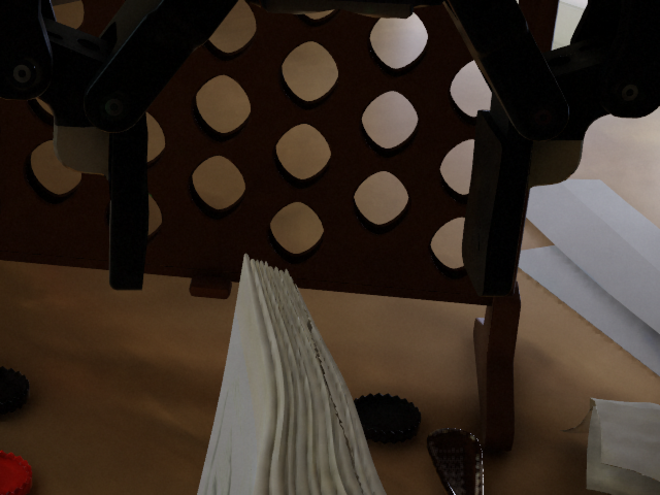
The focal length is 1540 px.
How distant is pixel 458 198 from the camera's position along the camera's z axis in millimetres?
662

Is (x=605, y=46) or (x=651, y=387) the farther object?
(x=651, y=387)

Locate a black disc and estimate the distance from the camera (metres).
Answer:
(394, 411), 0.666 metres

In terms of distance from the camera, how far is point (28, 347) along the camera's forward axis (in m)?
0.699

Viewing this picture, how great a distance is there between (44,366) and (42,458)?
0.236 feet

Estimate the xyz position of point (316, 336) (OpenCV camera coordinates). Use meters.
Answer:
(-0.003, 0.022, 0.386)

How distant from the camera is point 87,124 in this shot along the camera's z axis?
1.028 ft

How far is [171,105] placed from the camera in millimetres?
637

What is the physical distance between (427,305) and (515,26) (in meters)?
0.467

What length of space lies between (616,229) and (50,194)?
339 millimetres

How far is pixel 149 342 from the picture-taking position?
711mm

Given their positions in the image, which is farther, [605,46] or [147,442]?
[147,442]

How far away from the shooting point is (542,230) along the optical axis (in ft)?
2.786

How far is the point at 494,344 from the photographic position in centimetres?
67.1

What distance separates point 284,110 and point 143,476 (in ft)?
0.525

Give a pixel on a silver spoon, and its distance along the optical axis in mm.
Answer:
(463, 448), 650 mm

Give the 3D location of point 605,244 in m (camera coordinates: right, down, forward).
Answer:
(0.150, -0.001, 0.838)

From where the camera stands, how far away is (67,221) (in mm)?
663

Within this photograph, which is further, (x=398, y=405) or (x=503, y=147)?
(x=398, y=405)
